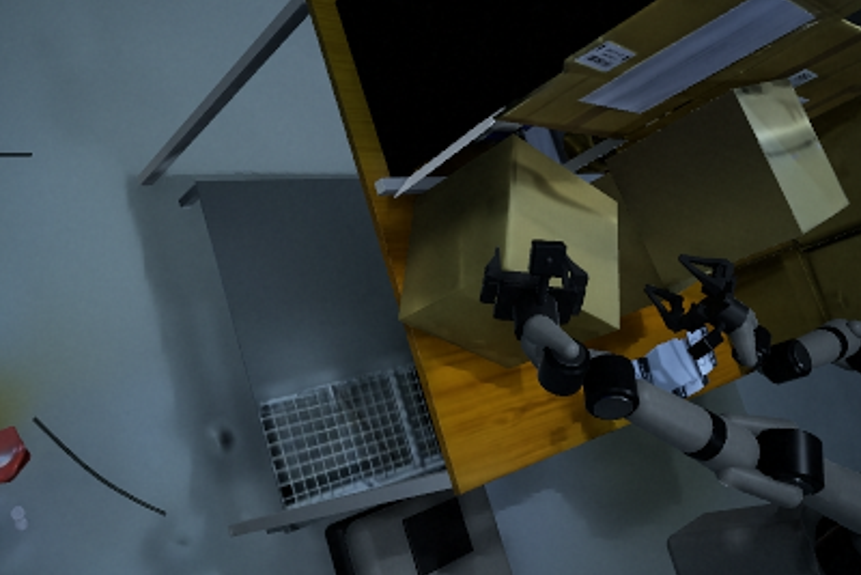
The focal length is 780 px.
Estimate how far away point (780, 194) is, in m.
1.212
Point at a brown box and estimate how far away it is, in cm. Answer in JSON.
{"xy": [765, 149], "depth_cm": 121.9}
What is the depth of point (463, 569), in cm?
208.6
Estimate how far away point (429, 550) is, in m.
2.028
